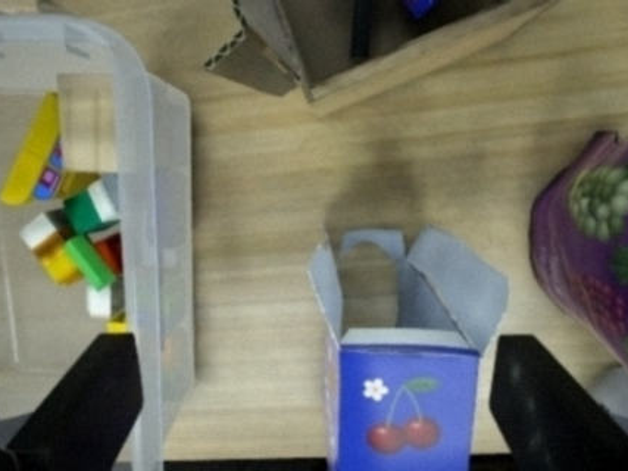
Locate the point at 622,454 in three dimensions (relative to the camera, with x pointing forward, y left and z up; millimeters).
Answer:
(68, -48, -34)

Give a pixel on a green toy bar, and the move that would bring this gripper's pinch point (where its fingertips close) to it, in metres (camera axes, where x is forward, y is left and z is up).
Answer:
(97, 264), offset (0.240, 0.182, 0.004)

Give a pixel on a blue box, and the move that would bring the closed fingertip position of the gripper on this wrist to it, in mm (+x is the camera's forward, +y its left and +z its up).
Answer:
(418, 398), offset (100, -52, -53)

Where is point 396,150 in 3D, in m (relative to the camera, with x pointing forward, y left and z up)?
(0.363, -0.069, 0.071)

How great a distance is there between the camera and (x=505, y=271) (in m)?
0.377

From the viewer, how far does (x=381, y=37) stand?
34.1 cm

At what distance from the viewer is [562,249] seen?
12.53 inches

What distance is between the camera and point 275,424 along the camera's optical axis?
426mm

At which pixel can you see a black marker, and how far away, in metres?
(361, 31), 0.327 metres

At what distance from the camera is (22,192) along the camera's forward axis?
0.324 m

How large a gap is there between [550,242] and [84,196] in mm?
374

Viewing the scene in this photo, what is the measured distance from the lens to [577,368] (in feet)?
1.280

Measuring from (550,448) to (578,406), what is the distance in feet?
0.033

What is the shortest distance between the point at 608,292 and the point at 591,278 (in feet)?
0.049

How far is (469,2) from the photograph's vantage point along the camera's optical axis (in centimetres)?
33.1

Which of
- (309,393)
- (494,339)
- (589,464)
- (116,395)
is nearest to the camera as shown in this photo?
(589,464)

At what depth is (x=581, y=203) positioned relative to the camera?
0.295 meters

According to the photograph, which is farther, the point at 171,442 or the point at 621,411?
the point at 171,442

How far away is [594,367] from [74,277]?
46.6cm
